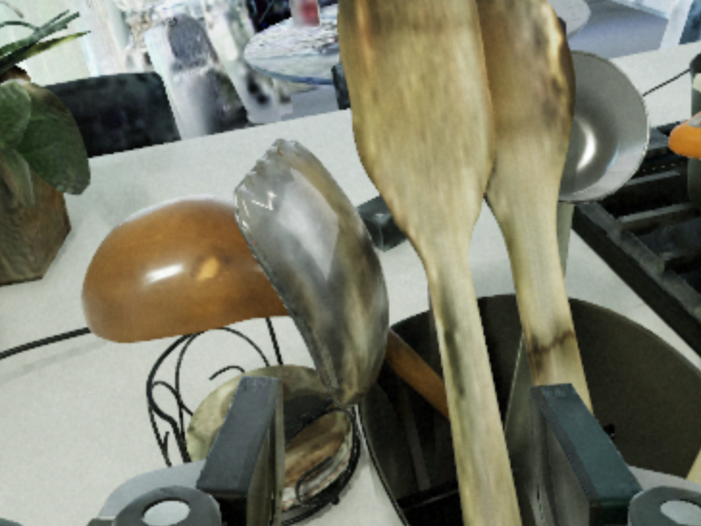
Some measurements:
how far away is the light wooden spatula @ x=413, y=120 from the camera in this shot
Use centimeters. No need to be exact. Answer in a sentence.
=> It's 27 cm away.
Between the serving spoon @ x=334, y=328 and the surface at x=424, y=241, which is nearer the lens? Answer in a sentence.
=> The serving spoon @ x=334, y=328 is closest.
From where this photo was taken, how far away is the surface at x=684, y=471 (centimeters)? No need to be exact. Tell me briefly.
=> Around 25 cm.
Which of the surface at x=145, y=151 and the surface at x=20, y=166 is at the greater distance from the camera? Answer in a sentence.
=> The surface at x=145, y=151 is farther.
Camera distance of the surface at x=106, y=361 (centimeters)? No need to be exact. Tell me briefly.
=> 55 cm.
